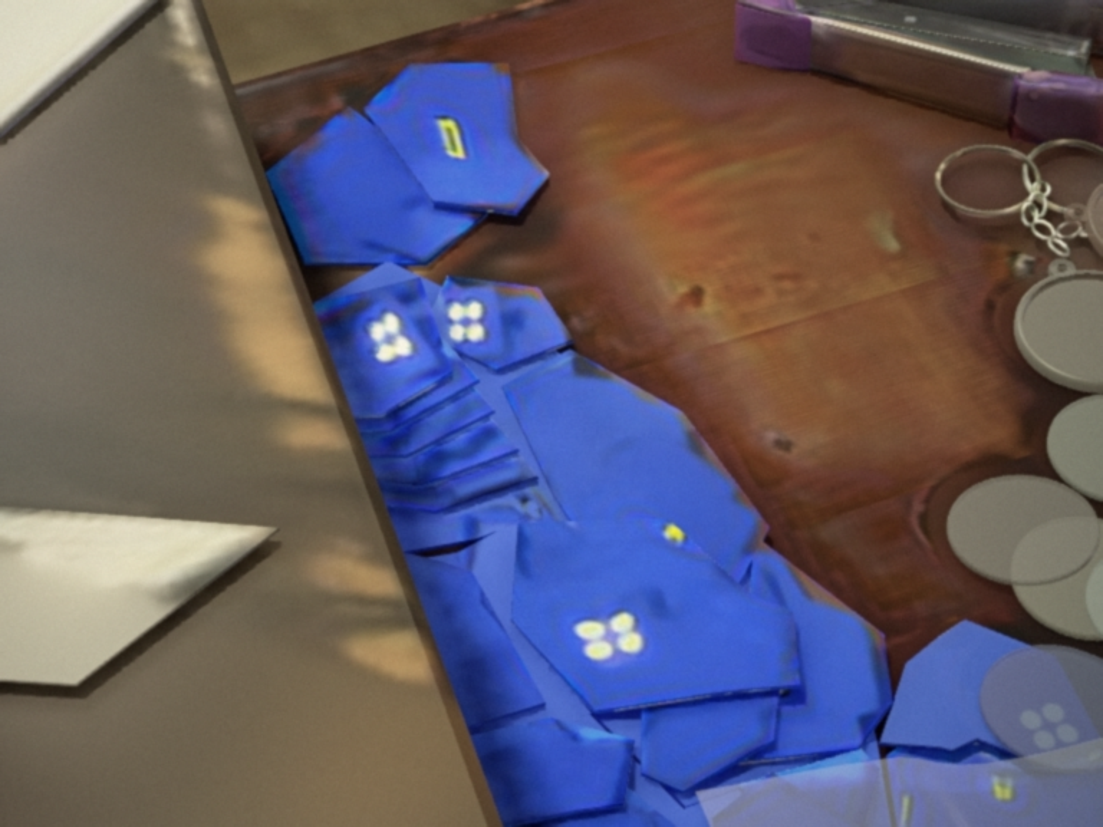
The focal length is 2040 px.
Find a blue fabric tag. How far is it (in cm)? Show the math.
Pixel: (707, 727)
Edge pixels: (640, 753), (774, 734)
Span in pixels = √((774 − 640)² + (753 − 734)²) = 135 px
Real span ≈ 3.1 cm
Distance from the camera = focal length × real span ÷ span in pixels = 2040 × 3.1 ÷ 135 = 46.8 cm
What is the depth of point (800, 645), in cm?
48.0
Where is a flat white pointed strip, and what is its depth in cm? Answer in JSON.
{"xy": [75, 589], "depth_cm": 27.0}
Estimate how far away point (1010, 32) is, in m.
0.605
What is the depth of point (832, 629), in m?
0.483
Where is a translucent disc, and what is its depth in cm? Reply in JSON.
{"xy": [1014, 536], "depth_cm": 49.9}
